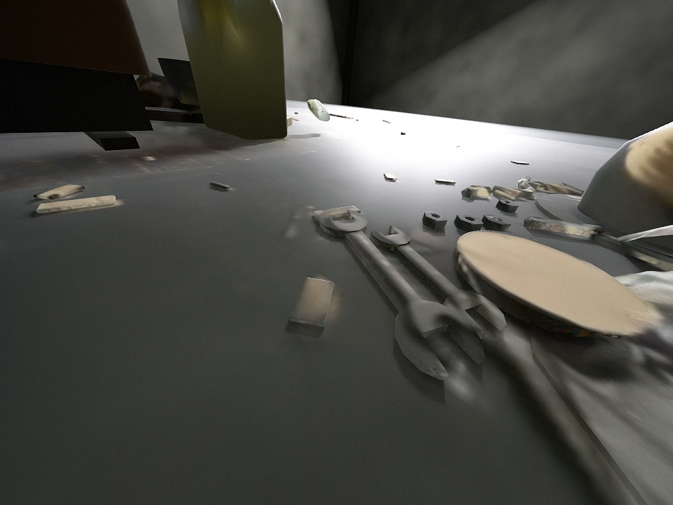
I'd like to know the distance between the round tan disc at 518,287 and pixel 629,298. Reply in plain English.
The distance separating the round tan disc at 518,287 and pixel 629,298 is roughly 8.4cm.
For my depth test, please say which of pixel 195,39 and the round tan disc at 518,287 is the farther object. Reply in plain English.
In this photo, of pixel 195,39 and the round tan disc at 518,287, the more distant one is pixel 195,39.
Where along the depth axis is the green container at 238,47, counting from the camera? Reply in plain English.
The range from the camera to the green container at 238,47 is 47.6cm.
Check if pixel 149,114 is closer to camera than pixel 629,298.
no
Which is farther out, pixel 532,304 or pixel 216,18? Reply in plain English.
Of pixel 532,304 and pixel 216,18, the more remote from the camera is pixel 216,18.
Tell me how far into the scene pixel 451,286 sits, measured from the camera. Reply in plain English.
Looking through the camera, pixel 451,286 is about 15.9cm away.
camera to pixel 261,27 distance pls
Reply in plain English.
Along the camera's viewing axis, pixel 261,27 is 48.5cm out.
